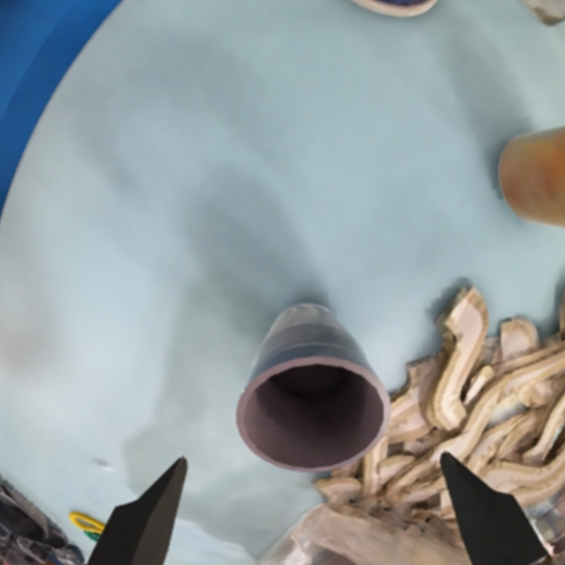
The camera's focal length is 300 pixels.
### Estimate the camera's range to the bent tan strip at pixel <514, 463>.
about 18.9cm

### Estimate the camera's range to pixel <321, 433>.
about 14.9cm

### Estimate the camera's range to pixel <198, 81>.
about 16.8cm

